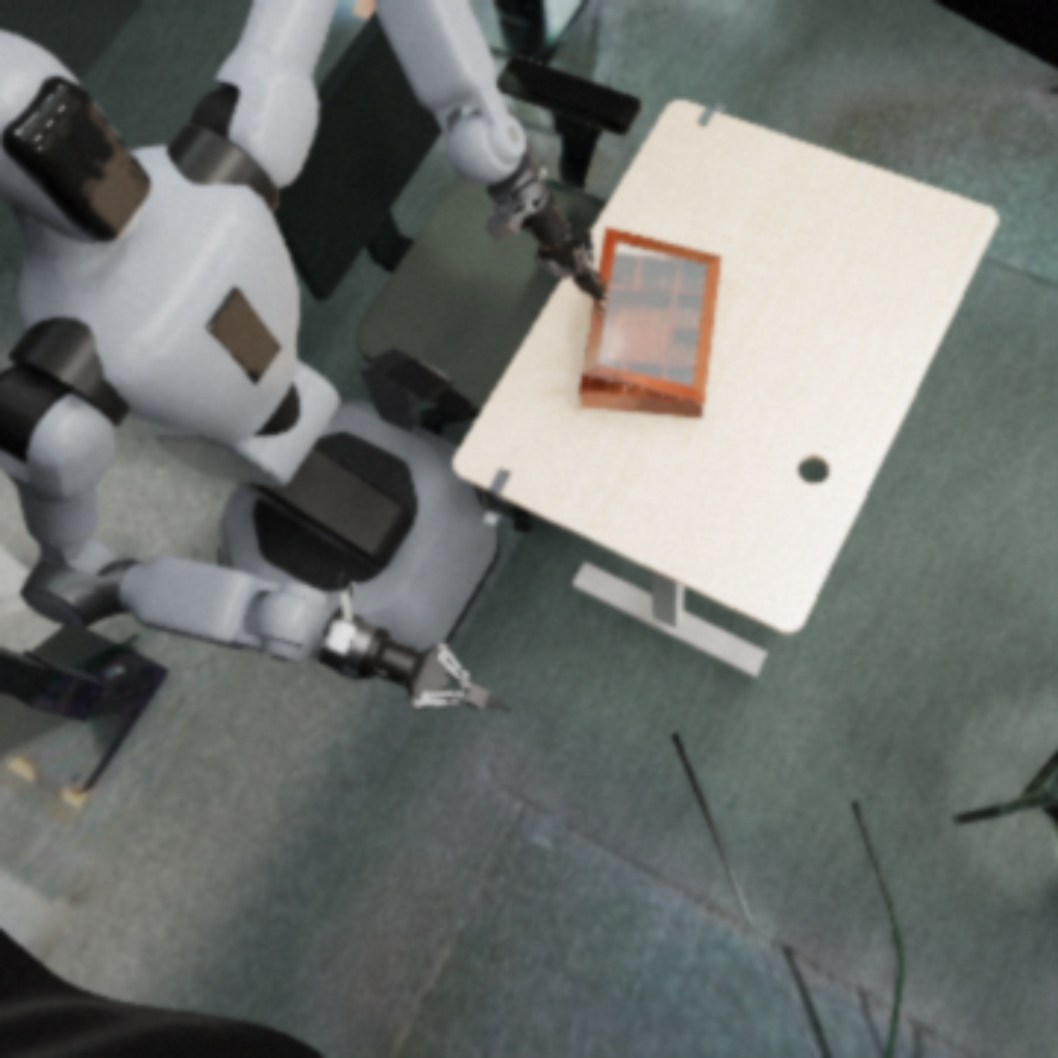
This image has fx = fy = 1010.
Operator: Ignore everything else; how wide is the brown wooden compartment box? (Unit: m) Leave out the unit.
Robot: 0.19
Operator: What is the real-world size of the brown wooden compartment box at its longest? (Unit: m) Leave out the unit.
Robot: 0.28
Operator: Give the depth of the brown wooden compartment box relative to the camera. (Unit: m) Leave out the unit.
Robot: 1.54
